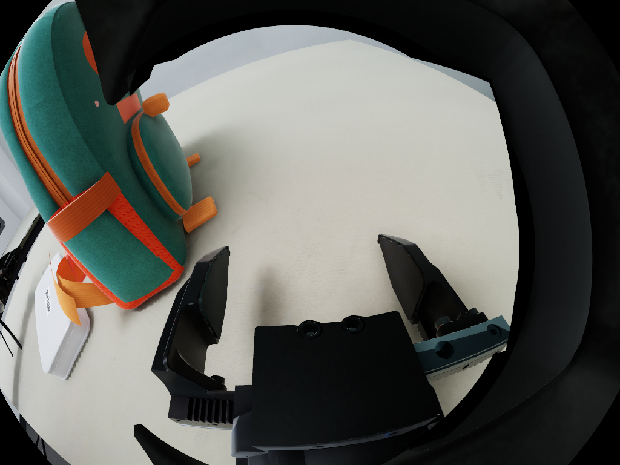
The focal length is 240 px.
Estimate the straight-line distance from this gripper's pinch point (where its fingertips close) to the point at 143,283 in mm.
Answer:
121

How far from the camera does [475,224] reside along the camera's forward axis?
14.0 cm

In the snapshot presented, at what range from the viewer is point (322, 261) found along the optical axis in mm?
152

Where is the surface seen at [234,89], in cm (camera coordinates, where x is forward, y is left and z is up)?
(51.1, 19.3, 36.3)

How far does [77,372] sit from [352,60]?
732mm

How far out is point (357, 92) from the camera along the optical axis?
317 mm

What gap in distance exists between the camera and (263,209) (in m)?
0.195

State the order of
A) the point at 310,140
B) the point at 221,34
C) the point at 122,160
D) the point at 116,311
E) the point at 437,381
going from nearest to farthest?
the point at 221,34 < the point at 437,381 < the point at 122,160 < the point at 116,311 < the point at 310,140

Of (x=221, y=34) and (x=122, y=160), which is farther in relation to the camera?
(x=122, y=160)

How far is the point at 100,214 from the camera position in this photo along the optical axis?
0.100 m

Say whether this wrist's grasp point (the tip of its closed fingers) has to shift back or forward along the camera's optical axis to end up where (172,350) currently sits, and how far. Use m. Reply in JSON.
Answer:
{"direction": "back", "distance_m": 0.071}

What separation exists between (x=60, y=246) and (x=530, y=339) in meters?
0.585

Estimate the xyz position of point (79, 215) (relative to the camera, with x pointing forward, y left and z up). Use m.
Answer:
(0.086, 0.125, 0.009)

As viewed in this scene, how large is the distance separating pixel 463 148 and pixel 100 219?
0.296 meters

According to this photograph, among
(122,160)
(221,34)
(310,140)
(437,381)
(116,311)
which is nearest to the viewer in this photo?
(221,34)

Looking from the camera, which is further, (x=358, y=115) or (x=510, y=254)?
(x=358, y=115)

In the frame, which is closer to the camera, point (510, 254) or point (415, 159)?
point (510, 254)

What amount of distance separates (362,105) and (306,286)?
0.254 metres

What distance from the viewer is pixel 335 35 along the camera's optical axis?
1003 mm

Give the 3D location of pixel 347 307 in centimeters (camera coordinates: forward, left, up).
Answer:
(12.9, -2.1, -4.2)

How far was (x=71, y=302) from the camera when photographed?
0.351ft

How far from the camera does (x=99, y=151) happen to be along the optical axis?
9.3 centimetres

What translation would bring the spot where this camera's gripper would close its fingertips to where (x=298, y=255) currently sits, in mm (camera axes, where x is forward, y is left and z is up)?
(28, 5, -9)

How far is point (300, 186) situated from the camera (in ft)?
0.665

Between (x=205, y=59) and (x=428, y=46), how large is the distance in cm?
151.1

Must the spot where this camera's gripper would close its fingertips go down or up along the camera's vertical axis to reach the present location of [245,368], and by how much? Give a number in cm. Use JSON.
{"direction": "down", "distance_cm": 7.2}

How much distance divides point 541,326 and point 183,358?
3.42 inches
